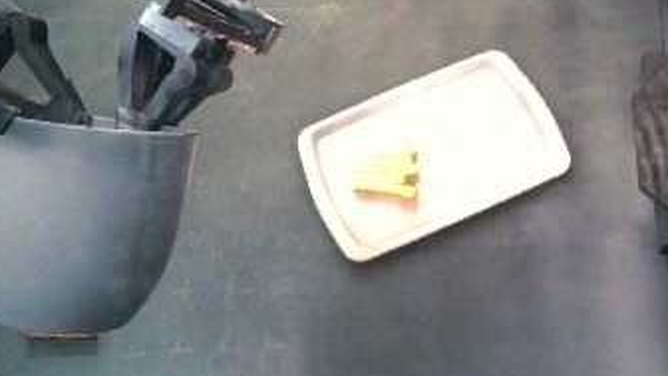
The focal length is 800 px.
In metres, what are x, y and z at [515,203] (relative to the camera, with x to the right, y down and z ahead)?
(0.158, 0.014, 0.689)

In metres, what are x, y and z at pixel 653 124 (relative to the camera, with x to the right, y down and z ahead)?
(0.265, -0.053, 0.650)

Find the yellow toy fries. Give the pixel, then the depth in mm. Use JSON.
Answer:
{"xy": [376, 176], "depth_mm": 711}

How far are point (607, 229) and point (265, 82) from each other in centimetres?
35.5

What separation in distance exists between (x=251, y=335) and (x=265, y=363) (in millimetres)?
28

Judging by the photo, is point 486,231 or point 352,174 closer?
point 486,231

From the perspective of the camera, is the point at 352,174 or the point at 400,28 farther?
the point at 400,28

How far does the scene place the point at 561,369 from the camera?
2.030 ft

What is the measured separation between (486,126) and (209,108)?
269 mm

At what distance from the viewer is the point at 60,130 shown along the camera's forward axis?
393 millimetres

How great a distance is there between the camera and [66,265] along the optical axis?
40.7cm

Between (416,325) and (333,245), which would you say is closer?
(416,325)

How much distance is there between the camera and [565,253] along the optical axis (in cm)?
66.0

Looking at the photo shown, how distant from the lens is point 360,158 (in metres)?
0.721

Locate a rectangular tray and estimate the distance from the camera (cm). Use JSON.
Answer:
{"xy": [492, 136], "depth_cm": 72.0}

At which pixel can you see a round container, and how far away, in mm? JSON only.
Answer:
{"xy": [28, 259], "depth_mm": 404}

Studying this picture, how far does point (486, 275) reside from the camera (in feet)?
2.182

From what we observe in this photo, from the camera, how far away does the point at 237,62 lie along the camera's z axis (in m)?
0.816

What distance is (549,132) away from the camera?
27.58 inches

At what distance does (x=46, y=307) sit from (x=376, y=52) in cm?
46.0
